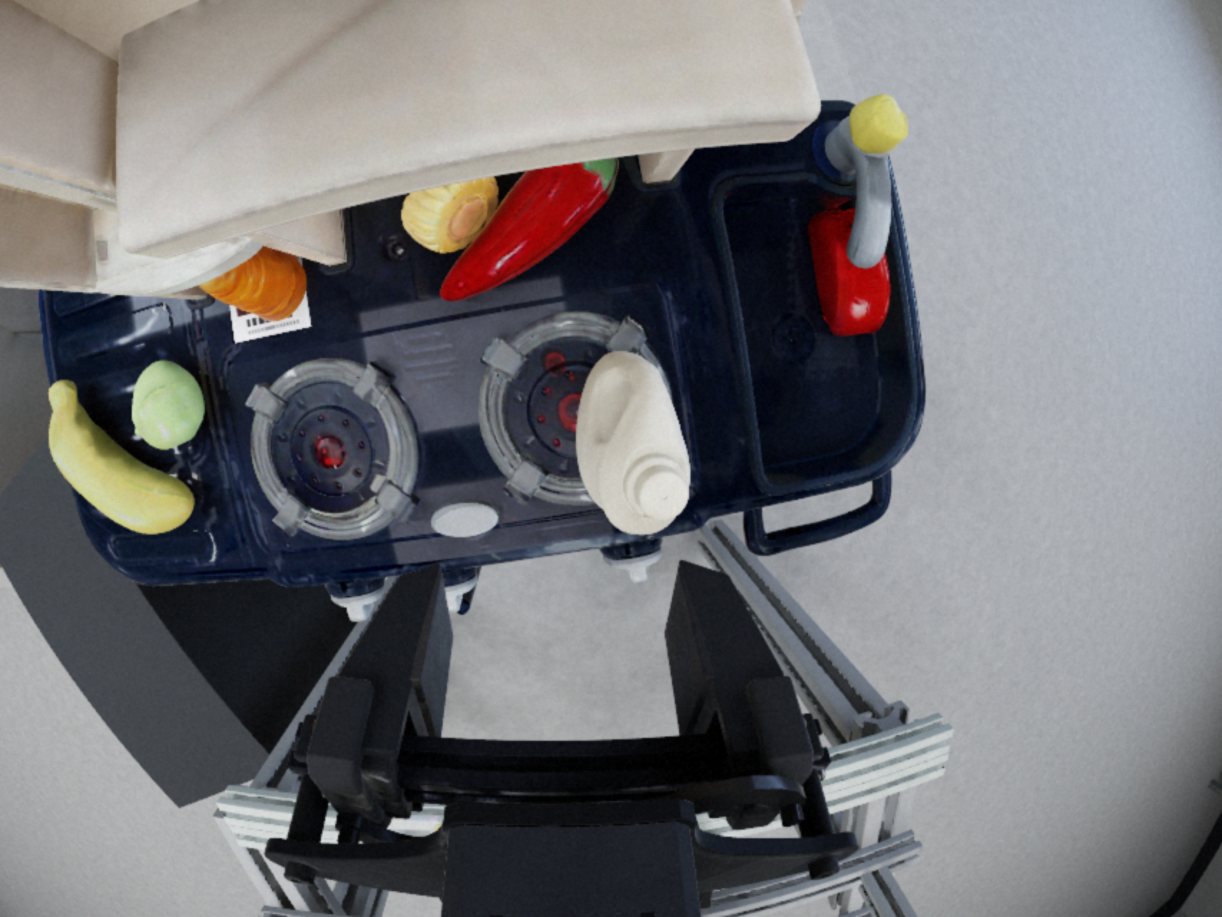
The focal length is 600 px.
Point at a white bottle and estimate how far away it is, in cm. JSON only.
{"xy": [629, 462], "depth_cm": 16.1}
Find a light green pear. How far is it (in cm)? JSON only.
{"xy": [166, 397], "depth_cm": 22.0}
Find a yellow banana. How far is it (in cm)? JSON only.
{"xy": [159, 503], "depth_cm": 22.9}
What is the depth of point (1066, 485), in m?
0.798
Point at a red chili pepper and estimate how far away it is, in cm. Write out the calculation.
Pixel: (552, 212)
Opposite edges: (502, 201), (552, 251)
Size in the image = √((552 − 502)² + (251 − 201)²) = 71 px
Real size ≈ 2.8 cm
Depth = focal length × real size / size in the image = 600 × 2.8 / 71 = 23.7 cm
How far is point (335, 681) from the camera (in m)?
0.092
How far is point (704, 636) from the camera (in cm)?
10.6
